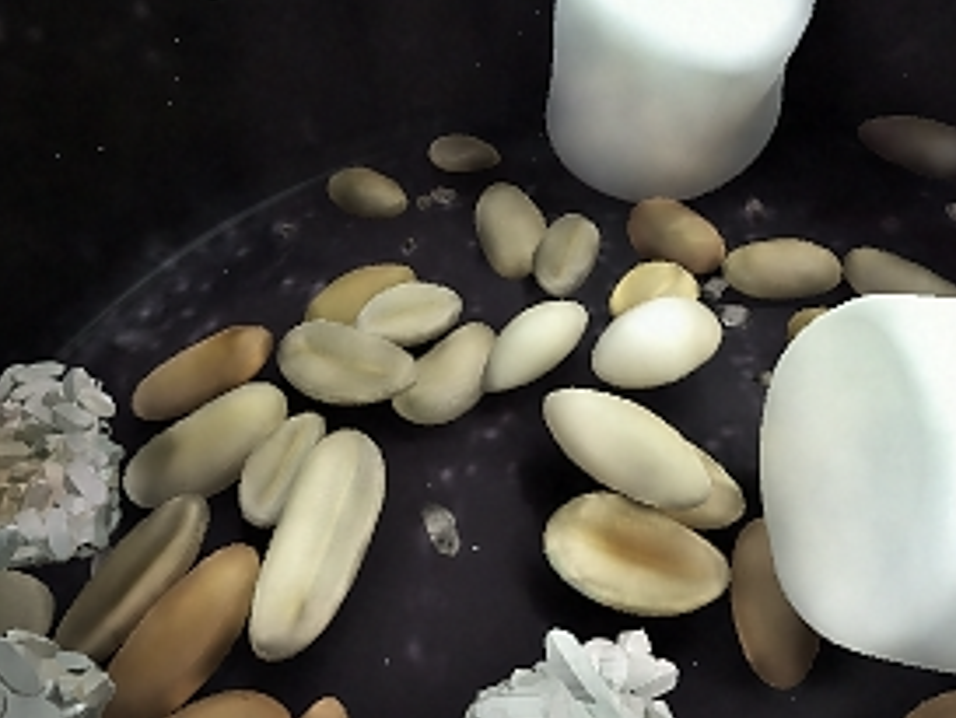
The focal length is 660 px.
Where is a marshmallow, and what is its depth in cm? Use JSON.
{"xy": [635, 68], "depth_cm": 7.3}
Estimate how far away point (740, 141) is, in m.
0.086
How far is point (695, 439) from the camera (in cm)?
6.9
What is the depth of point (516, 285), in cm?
8.6
